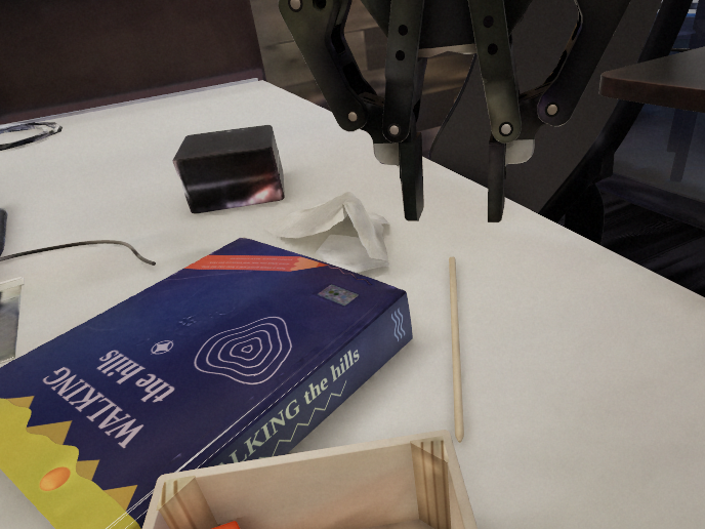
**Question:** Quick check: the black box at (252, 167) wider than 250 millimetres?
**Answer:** no

